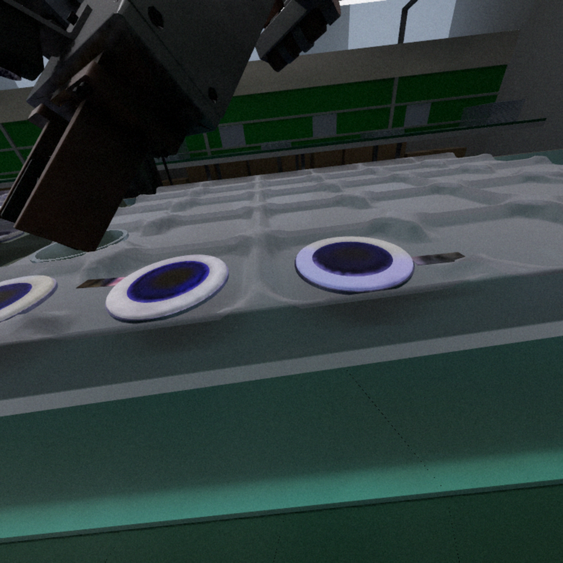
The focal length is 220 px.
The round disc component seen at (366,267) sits 76 millimetres from the camera.
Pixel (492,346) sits 62 millimetres from the camera.
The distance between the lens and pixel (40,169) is 125 millimetres.
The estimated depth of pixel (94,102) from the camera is 93 millimetres.
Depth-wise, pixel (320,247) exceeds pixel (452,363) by 34 millimetres.
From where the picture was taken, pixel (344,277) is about 72 millimetres away.
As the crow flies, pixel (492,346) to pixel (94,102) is 169 millimetres.
